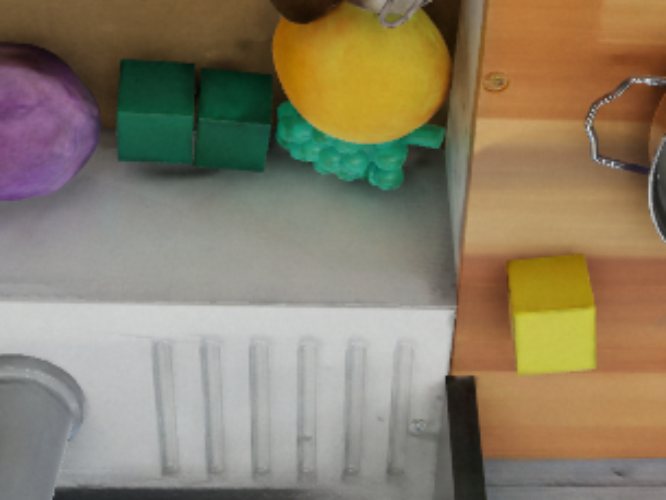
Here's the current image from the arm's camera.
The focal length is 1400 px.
distance from camera to the surface at (365, 381)?
54.4 cm
Can you measure the green block at (221, 125) to the surface at (239, 463)?
13.8 cm
From the camera, how far is the surface at (29, 291)?
52.2 cm
How much distance separates the camera from the surface at (239, 463)?
57.6 cm
